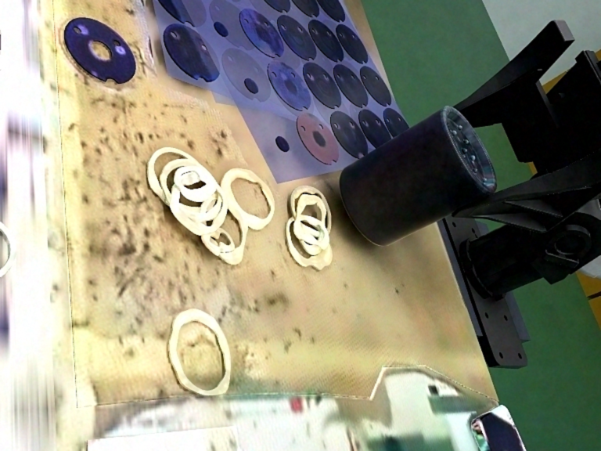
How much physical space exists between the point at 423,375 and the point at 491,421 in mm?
74

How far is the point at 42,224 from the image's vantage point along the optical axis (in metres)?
0.304

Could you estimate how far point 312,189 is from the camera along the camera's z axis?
0.480 meters

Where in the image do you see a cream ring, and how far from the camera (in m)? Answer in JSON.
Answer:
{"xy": [253, 223], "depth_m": 0.412}

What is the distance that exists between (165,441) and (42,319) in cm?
8.2

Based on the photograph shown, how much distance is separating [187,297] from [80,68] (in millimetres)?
151

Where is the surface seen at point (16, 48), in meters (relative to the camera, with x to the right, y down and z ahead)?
(-0.157, -0.098, 0.342)

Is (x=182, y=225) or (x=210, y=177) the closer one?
(x=182, y=225)

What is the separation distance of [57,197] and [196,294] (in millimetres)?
91

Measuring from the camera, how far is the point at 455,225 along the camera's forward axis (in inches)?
25.42

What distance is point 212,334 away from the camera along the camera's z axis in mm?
348

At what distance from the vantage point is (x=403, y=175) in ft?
1.453

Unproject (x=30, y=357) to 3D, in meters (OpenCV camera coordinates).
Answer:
(-0.118, 0.057, 0.270)

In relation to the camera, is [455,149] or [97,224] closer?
[97,224]

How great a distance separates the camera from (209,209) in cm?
38.8

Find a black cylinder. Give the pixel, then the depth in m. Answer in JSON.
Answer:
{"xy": [398, 199], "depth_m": 0.449}

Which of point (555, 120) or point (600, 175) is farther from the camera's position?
point (555, 120)

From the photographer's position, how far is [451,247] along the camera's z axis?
0.623m

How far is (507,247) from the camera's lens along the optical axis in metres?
0.590
